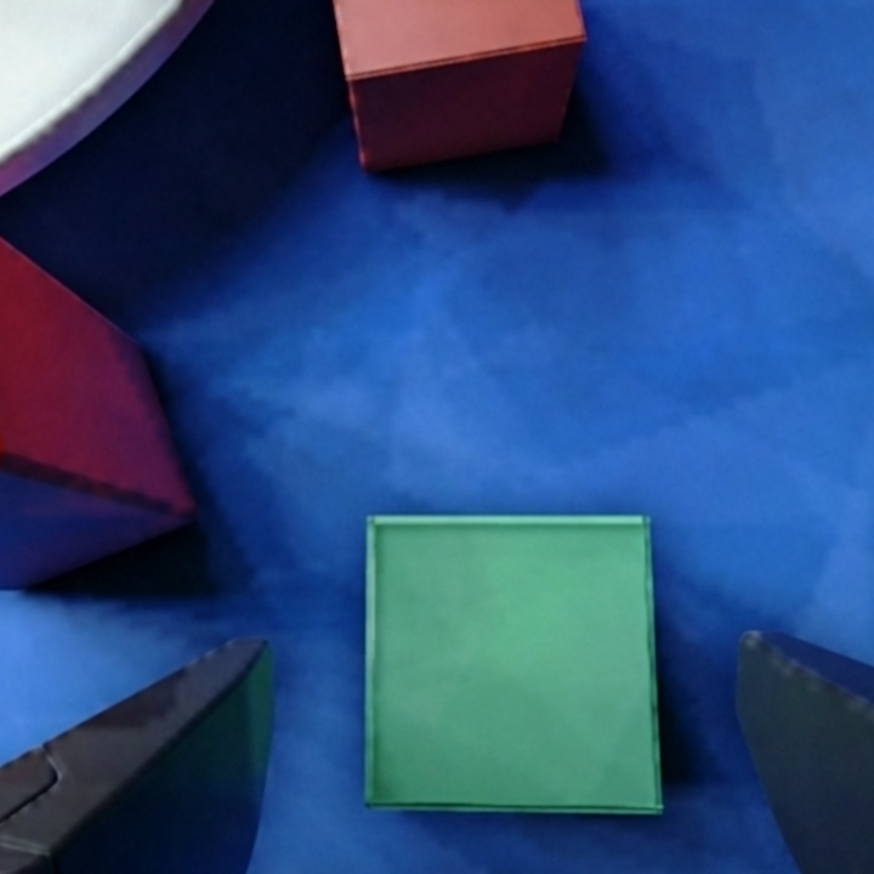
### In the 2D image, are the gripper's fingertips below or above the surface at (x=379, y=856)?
above

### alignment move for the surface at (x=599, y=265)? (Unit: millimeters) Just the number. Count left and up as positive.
-17, 45

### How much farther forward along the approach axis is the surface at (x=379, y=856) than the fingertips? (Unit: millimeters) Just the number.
10

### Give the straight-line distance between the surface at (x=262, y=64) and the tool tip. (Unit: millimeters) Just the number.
101

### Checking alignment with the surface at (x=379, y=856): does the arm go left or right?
left

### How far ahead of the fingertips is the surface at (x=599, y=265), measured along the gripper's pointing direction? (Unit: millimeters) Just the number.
43

